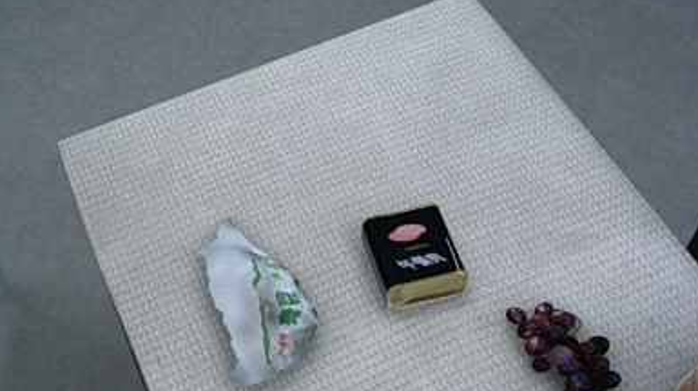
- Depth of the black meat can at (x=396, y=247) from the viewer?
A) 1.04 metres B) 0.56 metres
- A
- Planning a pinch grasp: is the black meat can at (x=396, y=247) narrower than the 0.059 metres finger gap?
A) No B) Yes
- A
